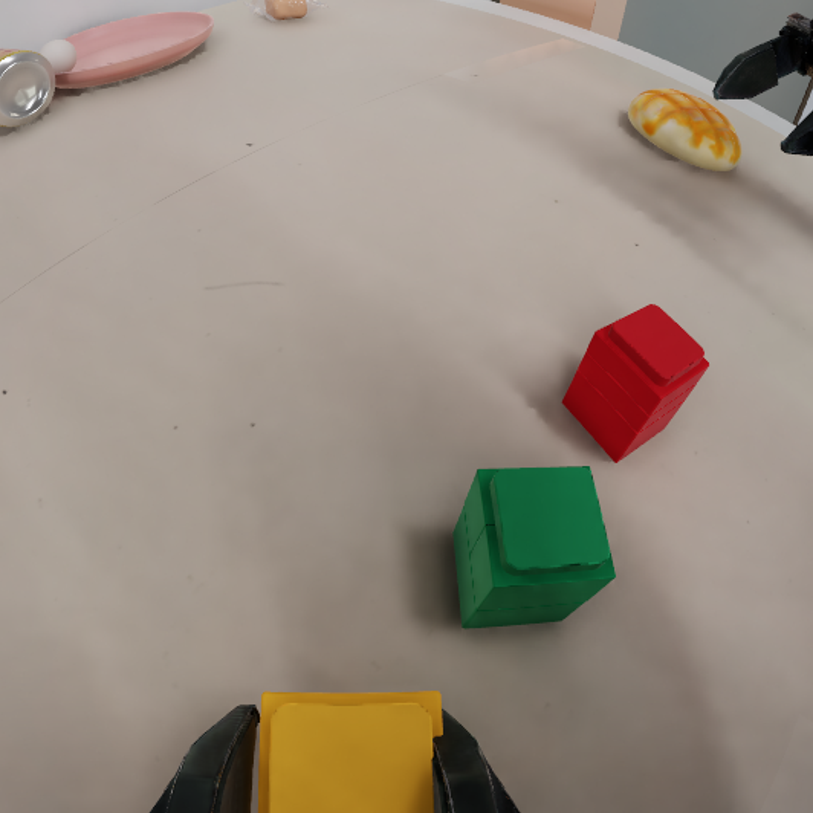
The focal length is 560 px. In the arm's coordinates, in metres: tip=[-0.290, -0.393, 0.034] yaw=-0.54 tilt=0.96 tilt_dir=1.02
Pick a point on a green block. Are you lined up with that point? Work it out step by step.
Green block: pixel (523, 573)
Going straight down, the gripper lands at: (349, 718)
Gap right in the image ≈ 0.039 m
Gap up in the image ≈ 0.028 m
Image right, in the arm's axes = (cos(yaw), sin(yaw)) = (cos(-0.54), sin(-0.54)) = (0.858, -0.514)
Image up, in the arm's axes = (-sin(yaw), cos(yaw)) = (0.514, 0.858)
Move = gap right × image right + gap up × image up = 0.039 × (0.858, -0.514) + 0.028 × (0.514, 0.858) = (0.048, 0.004) m
Goal = tip + move = (-0.290, -0.393) + (0.048, 0.004) = (-0.242, -0.389) m
Length of the move = √(0.048² + 0.004²) = 0.048 m
Lined up (within 0.02 m)? 0.048 ≥ 0.02, so no
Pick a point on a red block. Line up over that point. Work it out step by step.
Red block: pixel (631, 369)
Going straight down, the gripper lands at: (349, 718)
Gap right in the image ≈ 0.088 m
Gap up in the image ≈ 0.093 m
Image right, in the arm's axes = (cos(yaw), sin(yaw)) = (cos(-0.54), sin(-0.54)) = (0.858, -0.514)
Image up, in the arm's axes = (-sin(yaw), cos(yaw)) = (0.514, 0.858)
Move = gap right × image right + gap up × image up = 0.088 × (0.858, -0.514) + 0.093 × (0.514, 0.858) = (0.123, 0.035) m
Goal = tip + move = (-0.290, -0.393) + (0.123, 0.035) = (-0.167, -0.358) m
Length of the move = √(0.123² + 0.035²) = 0.128 m
Lined up already (within 0.02 m)? 0.128 ≥ 0.02, so no
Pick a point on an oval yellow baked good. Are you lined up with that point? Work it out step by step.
Oval yellow baked good: pixel (686, 123)
Going straight down, the gripper lands at: (349, 718)
Gap right in the image ≈ 0.241 m
Gap up in the image ≈ 0.345 m
Image right, in the arm's axes = (cos(yaw), sin(yaw)) = (cos(-0.54), sin(-0.54)) = (0.858, -0.514)
Image up, in the arm's axes = (-sin(yaw), cos(yaw)) = (0.514, 0.858)
Move = gap right × image right + gap up × image up = 0.241 × (0.858, -0.514) + 0.345 × (0.514, 0.858) = (0.384, 0.172) m
Goal = tip + move = (-0.290, -0.393) + (0.384, 0.172) = (0.094, -0.221) m
Length of the move = √(0.384² + 0.172²) = 0.421 m
Lined up (within 0.02 m)? 0.421 ≥ 0.02, so no
